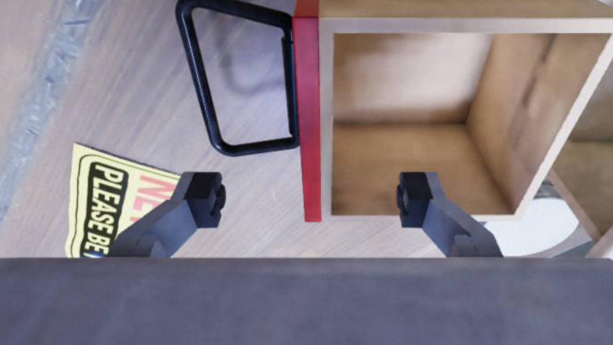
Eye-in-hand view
Question: What's the straight-line gap from fingertip to the surface at <79, 78>? [centimeters]
Answer: 19.2 centimetres.

Question: For the fingertips, which is closer: the drawer at <490, 124> or the surface at <542, 187>?
Answer: The drawer at <490, 124>.

